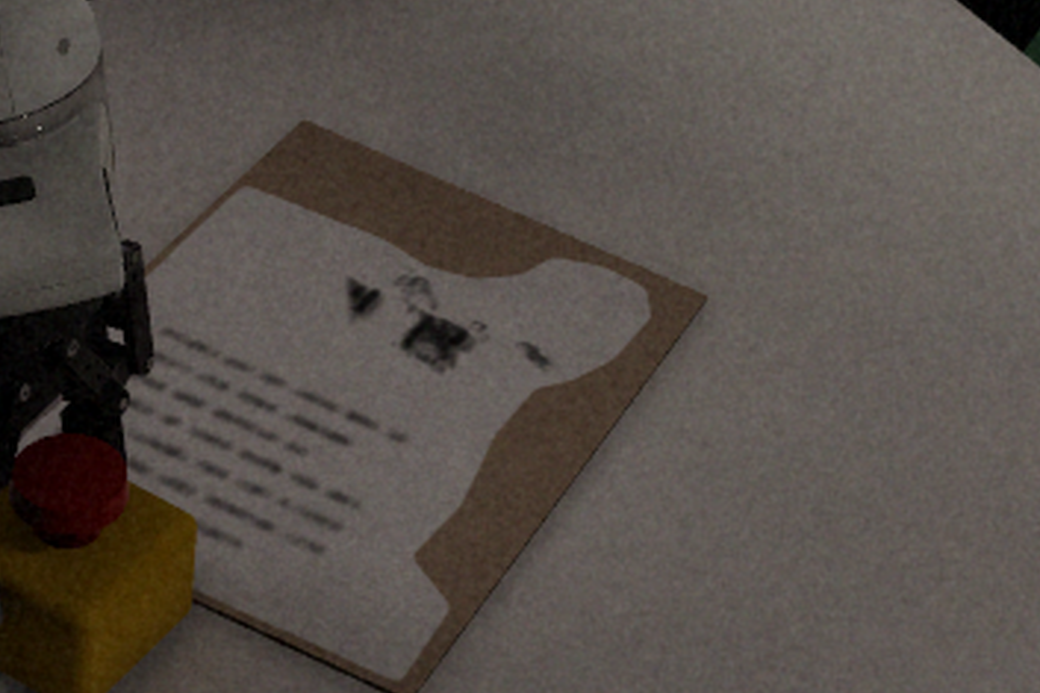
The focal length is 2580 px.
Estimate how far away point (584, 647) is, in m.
1.039
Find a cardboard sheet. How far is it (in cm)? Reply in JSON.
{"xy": [452, 381], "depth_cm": 112.9}
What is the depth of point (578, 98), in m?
1.306
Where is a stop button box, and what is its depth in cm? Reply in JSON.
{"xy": [72, 606], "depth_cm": 92.5}
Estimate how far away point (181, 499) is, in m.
1.044
